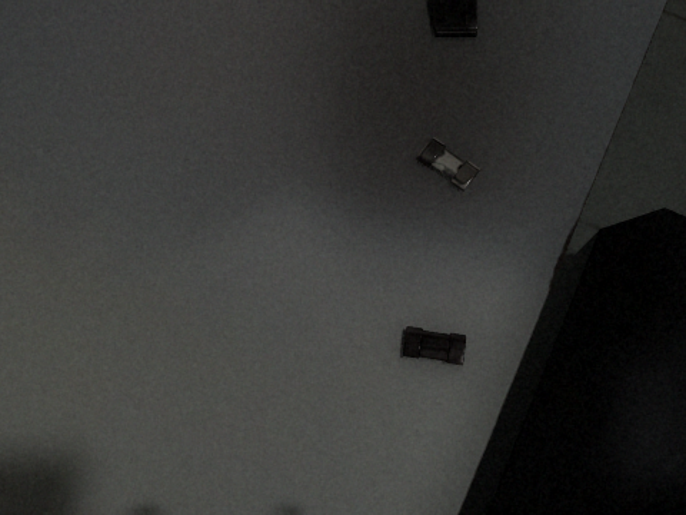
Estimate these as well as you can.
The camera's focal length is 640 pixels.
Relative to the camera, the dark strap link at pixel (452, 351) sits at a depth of 19.9 centimetres.
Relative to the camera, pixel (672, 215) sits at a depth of 74.7 centimetres.
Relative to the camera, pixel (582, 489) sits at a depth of 65.3 centimetres.
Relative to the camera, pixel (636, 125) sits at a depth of 105.5 centimetres.
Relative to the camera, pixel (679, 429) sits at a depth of 66.8 centimetres.
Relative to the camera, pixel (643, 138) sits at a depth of 104.7 centimetres.
